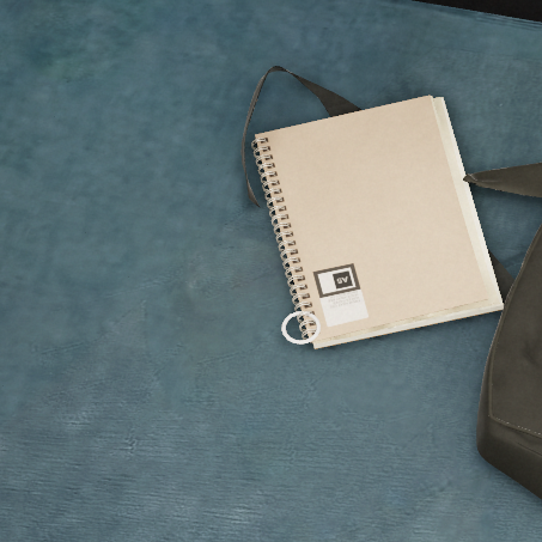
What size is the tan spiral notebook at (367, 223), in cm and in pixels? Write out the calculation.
True span ≈ 15.7 cm
Edges: (278, 243), (472, 200)
Apparent span = √((472 − 278)² + (243 − 200)²) = 199 px
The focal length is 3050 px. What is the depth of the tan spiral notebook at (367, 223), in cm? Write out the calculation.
Distance from the camera = focal length × true span ÷ apparent span = 3050 × 15.7 ÷ 199 = 240.6 cm
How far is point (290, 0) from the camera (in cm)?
253.7
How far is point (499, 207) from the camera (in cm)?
242.2
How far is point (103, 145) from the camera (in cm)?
245.6
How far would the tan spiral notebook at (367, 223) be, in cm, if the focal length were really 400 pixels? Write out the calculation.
Distance from the camera = focal length × true span ÷ apparent span = 400 × 15.7 ÷ 199 = 31.6 cm
